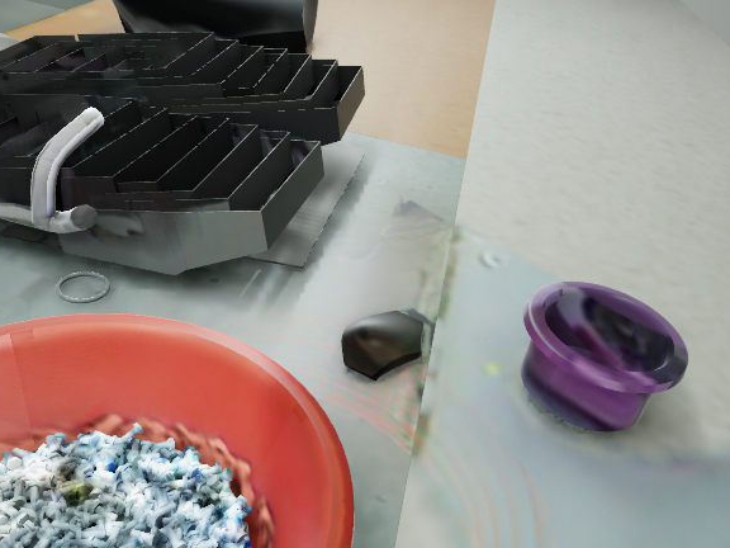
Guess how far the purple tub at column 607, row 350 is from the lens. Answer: 51.0cm
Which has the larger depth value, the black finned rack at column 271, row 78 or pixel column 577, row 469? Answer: the black finned rack at column 271, row 78
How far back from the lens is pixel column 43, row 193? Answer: 46.6cm
